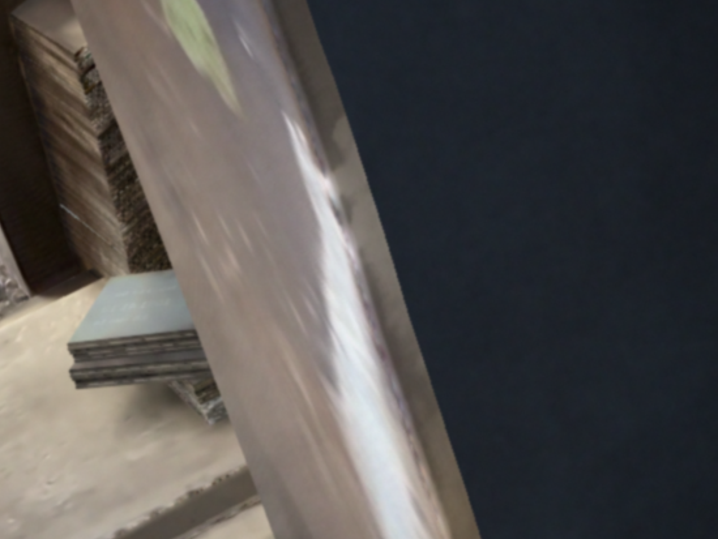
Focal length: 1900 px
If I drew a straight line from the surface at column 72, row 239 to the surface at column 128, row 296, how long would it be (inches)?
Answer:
7.5 in
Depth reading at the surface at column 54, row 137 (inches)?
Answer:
44.8 in
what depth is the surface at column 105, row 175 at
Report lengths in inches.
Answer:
42.1 in
